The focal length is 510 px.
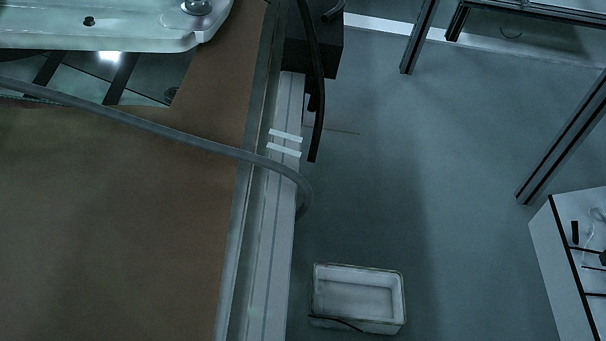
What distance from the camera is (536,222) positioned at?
48.38 inches

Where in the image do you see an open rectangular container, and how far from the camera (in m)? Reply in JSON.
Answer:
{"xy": [378, 312], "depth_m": 1.042}

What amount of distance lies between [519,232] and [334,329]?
1.792 ft

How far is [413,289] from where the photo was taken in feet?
3.590

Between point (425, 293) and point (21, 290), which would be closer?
point (21, 290)

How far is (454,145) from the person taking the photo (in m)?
1.421

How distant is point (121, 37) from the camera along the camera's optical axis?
25.6cm

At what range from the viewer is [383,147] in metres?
1.370

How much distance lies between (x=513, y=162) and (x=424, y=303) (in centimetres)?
55.5

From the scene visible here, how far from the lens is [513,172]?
1.385 m

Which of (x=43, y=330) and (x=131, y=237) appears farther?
(x=131, y=237)

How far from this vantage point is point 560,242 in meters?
1.123

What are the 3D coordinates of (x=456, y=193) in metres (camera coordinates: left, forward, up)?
(-0.391, 1.301, -0.058)

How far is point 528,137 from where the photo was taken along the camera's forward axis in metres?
1.493

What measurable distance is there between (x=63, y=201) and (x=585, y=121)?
1.124 m

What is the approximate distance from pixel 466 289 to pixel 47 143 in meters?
1.032

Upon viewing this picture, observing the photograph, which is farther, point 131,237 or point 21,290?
point 131,237

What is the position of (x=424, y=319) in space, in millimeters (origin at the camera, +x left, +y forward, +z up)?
(-250, 1052, -306)
